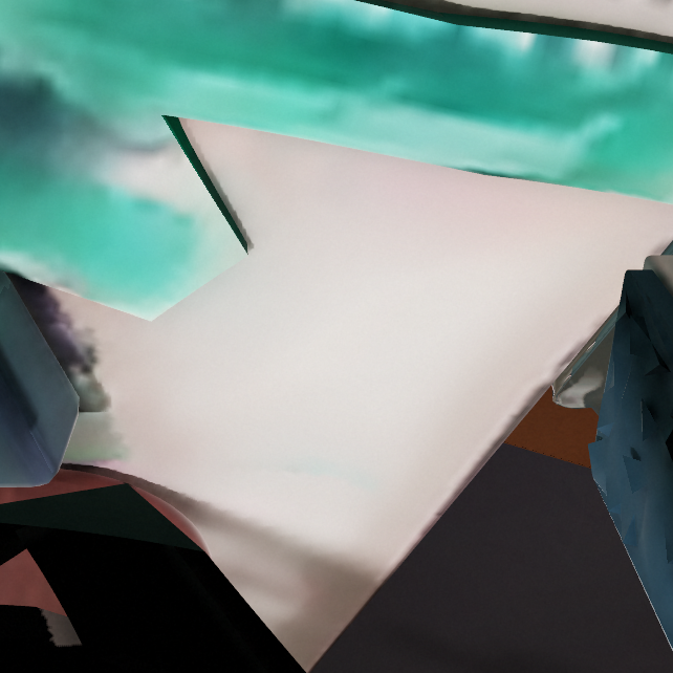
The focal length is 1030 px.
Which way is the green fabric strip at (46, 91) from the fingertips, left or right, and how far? Left 1.3 inches.
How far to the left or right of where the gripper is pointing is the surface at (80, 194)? Left 1.1 inches.
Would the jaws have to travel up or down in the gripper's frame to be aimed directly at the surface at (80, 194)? Down.
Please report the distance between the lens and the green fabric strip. About 7.3 inches.
